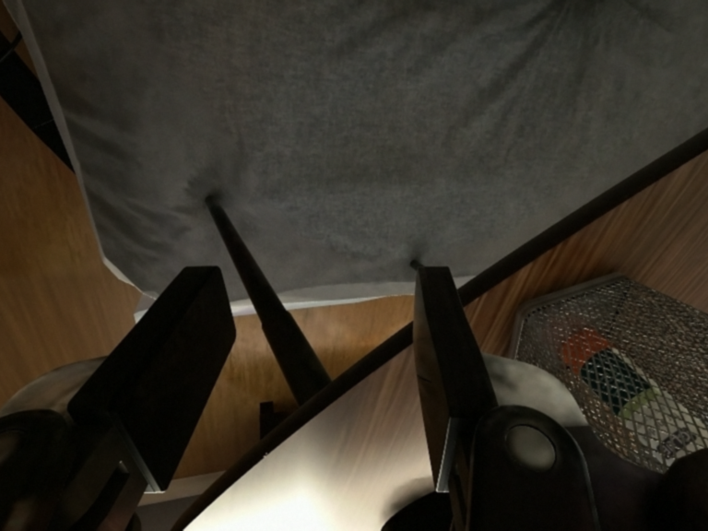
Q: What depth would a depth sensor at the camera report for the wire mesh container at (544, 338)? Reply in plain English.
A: The depth is 207 millimeters.
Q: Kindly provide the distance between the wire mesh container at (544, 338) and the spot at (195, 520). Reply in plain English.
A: About 227 millimeters.
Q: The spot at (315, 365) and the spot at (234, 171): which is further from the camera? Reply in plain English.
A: It would be the spot at (234, 171).
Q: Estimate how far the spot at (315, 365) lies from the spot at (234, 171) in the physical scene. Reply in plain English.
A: It comes to 396 millimeters.
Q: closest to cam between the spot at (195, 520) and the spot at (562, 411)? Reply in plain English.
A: The spot at (562, 411) is nearer the lens.
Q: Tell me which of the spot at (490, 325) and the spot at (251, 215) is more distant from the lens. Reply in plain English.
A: The more distant is the spot at (251, 215).
